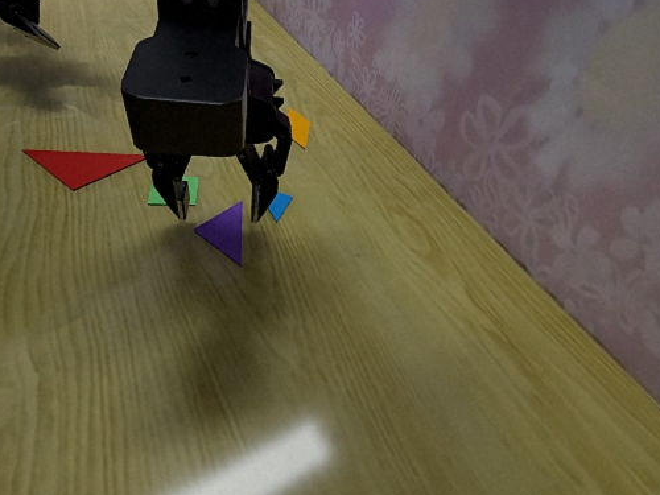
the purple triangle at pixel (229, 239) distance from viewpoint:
38.5 cm
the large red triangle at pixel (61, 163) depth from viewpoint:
42.3 cm
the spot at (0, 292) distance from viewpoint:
31.7 cm
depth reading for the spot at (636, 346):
34.1 cm
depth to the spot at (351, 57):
59.5 cm
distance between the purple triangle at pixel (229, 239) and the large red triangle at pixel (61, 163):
19.1 cm
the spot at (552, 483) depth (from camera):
28.0 cm
